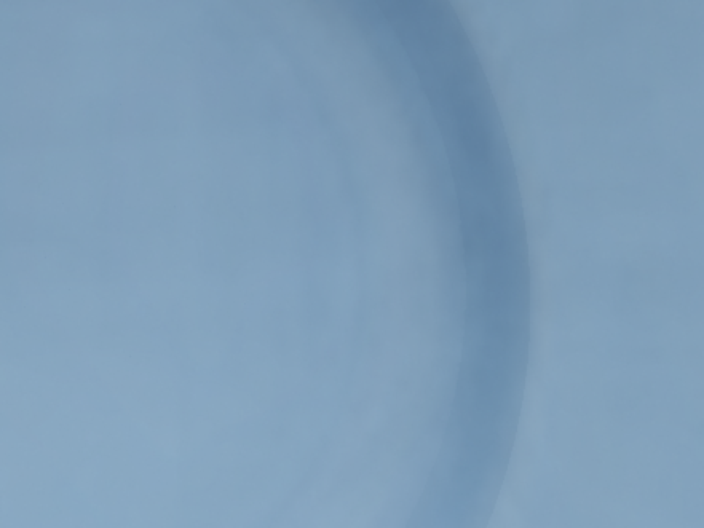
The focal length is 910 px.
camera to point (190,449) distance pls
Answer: ~6.5 inches.
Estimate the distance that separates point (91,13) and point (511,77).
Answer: ~2.8 inches.
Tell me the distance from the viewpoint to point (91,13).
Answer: ~5.9 inches.
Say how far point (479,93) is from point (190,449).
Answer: ~3.2 inches.
